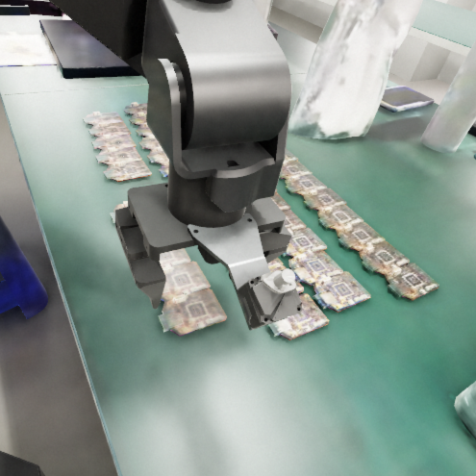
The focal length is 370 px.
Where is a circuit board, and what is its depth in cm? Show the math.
Position in the image: (177, 311)
Opposite edges: (159, 322), (219, 302)
Apparent span = sqrt((219 - 159)^2 + (322 - 302)^2) = 63 px
Physical span: about 6.3 cm
Depth = focal length * physical span / apparent span = 370 * 6.3 / 63 = 37.0 cm
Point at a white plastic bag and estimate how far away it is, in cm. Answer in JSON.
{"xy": [380, 14], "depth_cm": 53.0}
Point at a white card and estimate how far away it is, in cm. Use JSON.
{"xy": [11, 42], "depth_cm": 83.2}
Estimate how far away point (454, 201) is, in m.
0.564
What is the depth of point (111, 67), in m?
0.747
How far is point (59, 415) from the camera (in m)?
0.968
